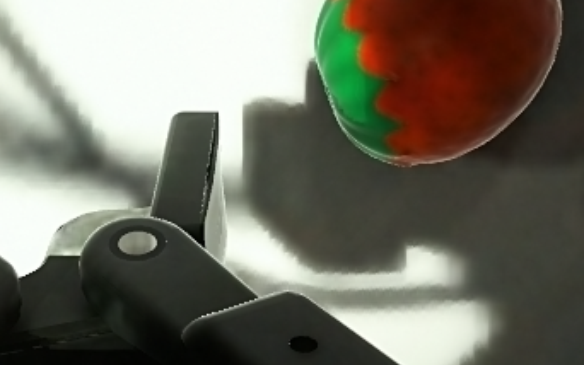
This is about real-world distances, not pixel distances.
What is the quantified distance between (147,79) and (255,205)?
0.129 ft

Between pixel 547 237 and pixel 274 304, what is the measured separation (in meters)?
0.173

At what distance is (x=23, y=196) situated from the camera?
0.253 meters

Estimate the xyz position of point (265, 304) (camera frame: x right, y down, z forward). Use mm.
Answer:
(-2, 11, 98)

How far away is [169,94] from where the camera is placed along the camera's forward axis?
0.242m

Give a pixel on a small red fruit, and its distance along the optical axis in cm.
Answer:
(448,43), 19.3 cm

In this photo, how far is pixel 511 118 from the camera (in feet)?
0.686

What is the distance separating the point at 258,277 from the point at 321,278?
15 millimetres

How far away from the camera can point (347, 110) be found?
0.206 metres

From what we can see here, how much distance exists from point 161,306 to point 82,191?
152 millimetres

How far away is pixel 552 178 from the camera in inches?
9.94

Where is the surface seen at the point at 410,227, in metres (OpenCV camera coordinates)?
(0.028, 0.011, 0.258)

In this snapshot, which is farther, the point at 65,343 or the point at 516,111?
the point at 516,111

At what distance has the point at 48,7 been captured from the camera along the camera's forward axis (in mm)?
232

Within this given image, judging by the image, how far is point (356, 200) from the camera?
0.254 m

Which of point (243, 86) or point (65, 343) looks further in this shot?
point (243, 86)

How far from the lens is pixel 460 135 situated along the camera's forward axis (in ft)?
0.668
